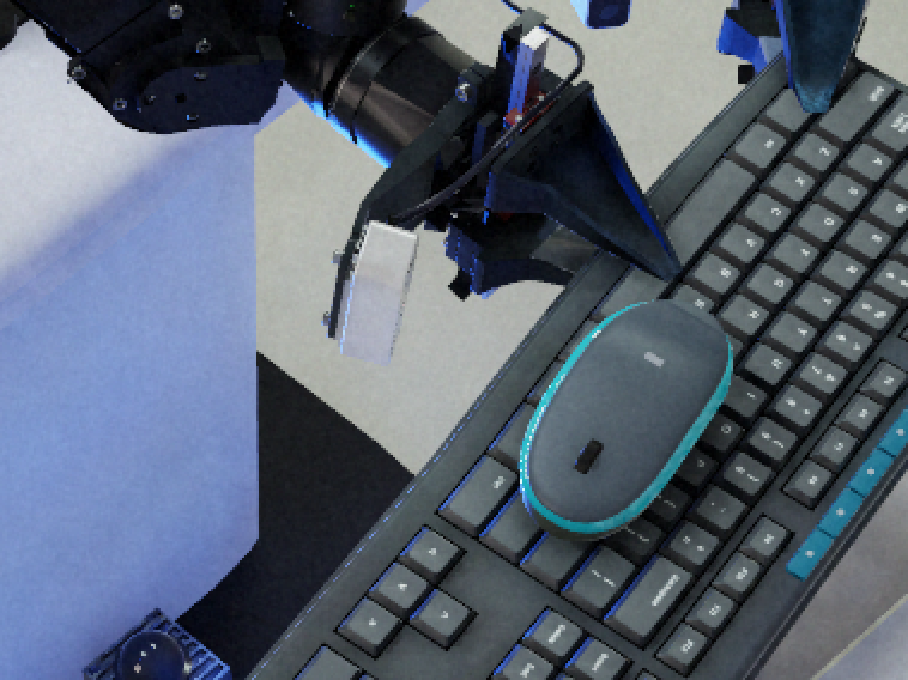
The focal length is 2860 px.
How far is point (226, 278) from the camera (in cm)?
176.2
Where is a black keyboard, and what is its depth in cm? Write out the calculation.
Pixel: (899, 274)
Edge pixels: (482, 390), (790, 629)
Size in the image = sqrt((790 - 482)**2 + (629 - 390)**2) = 390 px
True size ~ 15.0 cm
Distance from the camera = focal length * true size / size in the image = 2860 * 15.0 / 390 = 110.0 cm
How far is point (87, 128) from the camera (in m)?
1.399
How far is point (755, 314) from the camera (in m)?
1.126
